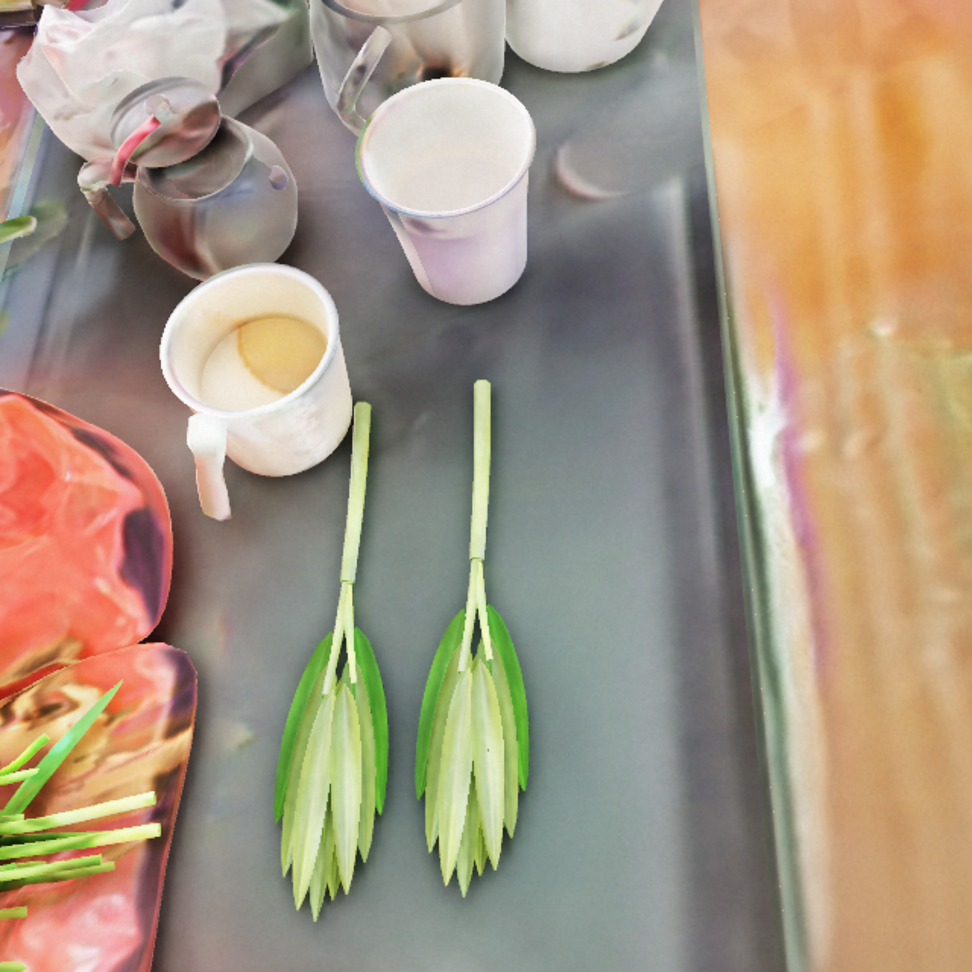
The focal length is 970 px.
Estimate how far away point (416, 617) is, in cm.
42.8
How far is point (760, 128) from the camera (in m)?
0.51
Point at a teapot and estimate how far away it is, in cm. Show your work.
Pixel: (251, 220)
Edges: (160, 256), (230, 117)
Size in the image = √((230 − 160)² + (256 − 117)²) = 156 px
Real size ≈ 7.7 cm
Distance from the camera = focal length × real size ÷ size in the image = 970 × 7.7 ÷ 156 = 47.9 cm
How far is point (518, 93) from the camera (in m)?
0.55
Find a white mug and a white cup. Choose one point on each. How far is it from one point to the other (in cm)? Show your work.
White mug: at (255, 356), depth ≈ 45.0 cm
White cup: at (473, 186), depth ≈ 49.6 cm
Offset across the image ≈ 13.7 cm
Depth offset = 49.6 − 45.0 = 4.6 cm
Straight-line distance = √(offset across the image² + depth offset²) = √(13.7² + 4.6²) = 14.5 cm
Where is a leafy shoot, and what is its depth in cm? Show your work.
Pixel: (327, 717)
Edges: (317, 920), (350, 583)
Size in the image = √((350 − 317)² + (920 − 583)²) = 339 px
Real size ≈ 13.6 cm
Distance from the camera = focal length × real size ÷ size in the image = 970 × 13.6 ÷ 339 = 38.9 cm
